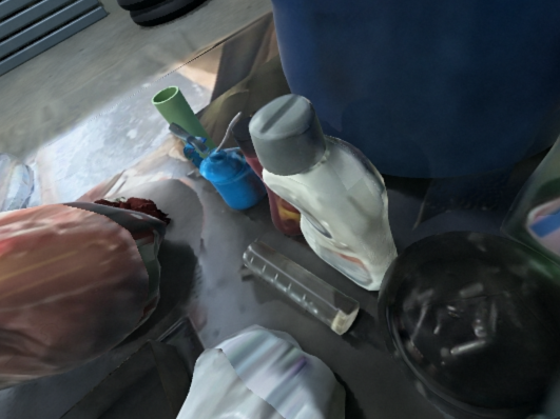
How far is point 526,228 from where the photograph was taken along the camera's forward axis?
0.696 feet

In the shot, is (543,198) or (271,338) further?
(271,338)

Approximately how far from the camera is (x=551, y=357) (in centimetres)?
20.0

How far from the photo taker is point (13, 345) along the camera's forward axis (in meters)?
0.285

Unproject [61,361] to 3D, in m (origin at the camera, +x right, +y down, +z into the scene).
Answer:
(-0.233, 0.165, 0.305)

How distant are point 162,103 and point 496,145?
17.58 inches

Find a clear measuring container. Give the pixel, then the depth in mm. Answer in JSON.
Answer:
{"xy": [312, 293], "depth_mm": 298}

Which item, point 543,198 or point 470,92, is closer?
point 543,198

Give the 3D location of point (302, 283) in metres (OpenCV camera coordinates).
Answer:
(0.028, 0.086, 0.308)

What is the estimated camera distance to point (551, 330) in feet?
0.687

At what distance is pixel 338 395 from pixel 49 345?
29.5cm

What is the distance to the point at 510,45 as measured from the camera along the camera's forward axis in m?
0.204

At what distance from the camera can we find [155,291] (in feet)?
1.180

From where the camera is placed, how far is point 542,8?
183 mm

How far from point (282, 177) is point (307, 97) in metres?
0.199

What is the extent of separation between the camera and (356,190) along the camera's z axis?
16.9 cm

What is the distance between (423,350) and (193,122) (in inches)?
17.66

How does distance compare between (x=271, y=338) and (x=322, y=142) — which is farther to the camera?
(x=271, y=338)
